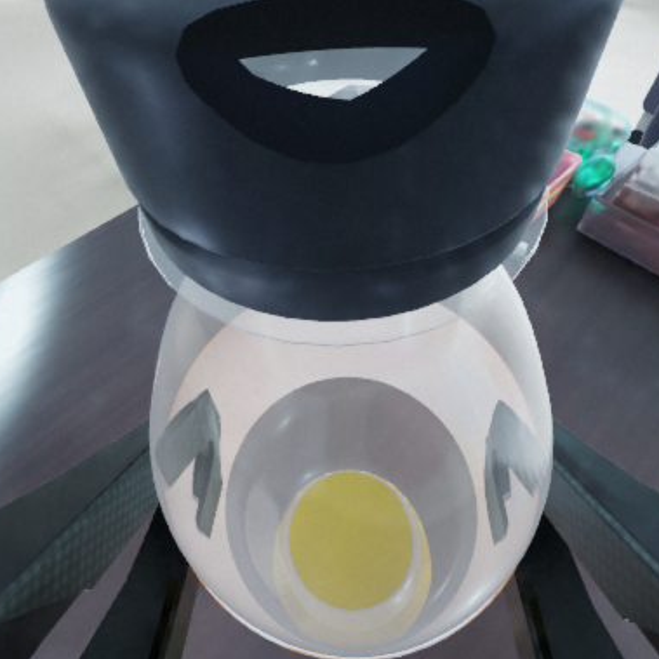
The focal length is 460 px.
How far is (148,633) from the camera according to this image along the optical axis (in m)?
0.08

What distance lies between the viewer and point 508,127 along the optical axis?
0.057ft

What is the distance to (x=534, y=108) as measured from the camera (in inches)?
0.69

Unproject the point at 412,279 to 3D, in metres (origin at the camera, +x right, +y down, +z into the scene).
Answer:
(0.004, -0.003, 0.024)

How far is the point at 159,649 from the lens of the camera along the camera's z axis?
3.20 inches

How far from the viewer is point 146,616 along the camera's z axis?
81 mm

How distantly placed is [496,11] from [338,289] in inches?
0.54

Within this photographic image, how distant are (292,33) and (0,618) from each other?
0.05m

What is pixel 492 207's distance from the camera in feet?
0.07

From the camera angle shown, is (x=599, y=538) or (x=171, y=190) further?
(x=599, y=538)

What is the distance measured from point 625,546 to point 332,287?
4.9 cm

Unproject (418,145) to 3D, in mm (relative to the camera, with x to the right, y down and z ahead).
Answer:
(3, -7, 17)

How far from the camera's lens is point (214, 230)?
0.070 feet

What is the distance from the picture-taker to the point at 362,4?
0.02 m

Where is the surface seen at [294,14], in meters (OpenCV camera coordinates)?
(-0.001, -0.013, 0.017)

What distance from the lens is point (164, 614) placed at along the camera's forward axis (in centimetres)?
8.2
